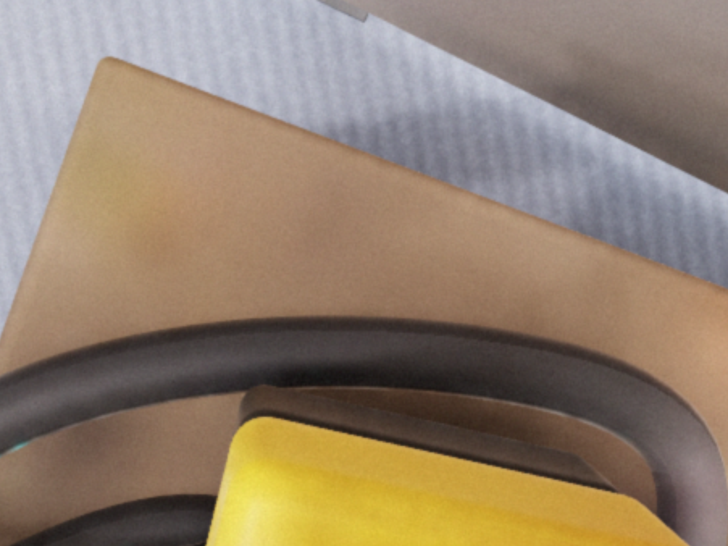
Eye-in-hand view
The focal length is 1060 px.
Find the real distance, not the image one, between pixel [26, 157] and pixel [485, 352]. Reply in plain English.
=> The segment joining pixel [26, 157] and pixel [485, 352] has a length of 62.9 cm.
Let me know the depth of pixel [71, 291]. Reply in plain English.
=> Along the camera's viewing axis, pixel [71, 291] is 22.5 cm out.
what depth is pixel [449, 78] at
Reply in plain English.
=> As far as I can tell, pixel [449, 78] is 80.5 cm from the camera.
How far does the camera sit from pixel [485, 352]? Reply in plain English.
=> The estimated depth of pixel [485, 352] from the camera is 22.6 cm.
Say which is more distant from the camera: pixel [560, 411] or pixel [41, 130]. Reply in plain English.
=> Of the two, pixel [560, 411] and pixel [41, 130], the farther is pixel [41, 130].
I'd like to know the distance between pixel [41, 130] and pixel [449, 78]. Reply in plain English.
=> The distance of pixel [41, 130] from pixel [449, 78] is about 30.9 cm.
